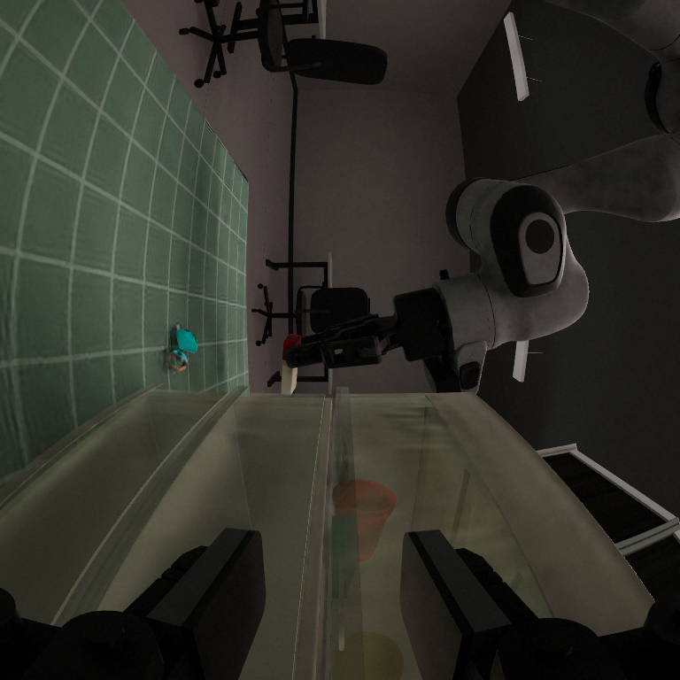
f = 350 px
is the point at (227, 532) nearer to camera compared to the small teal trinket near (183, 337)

yes

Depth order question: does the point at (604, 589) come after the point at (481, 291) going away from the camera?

no

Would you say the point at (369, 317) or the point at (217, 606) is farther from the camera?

the point at (369, 317)

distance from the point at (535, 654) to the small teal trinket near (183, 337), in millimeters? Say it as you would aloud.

two hundred eighty-four millimetres

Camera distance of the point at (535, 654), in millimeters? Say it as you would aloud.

twenty-one millimetres

